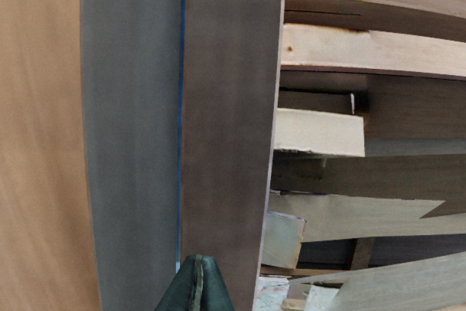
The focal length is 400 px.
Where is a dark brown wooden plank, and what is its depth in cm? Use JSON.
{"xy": [232, 130], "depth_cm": 12.7}
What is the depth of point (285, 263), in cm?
96.3
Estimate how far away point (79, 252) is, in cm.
23.8
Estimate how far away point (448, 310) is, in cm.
103.3
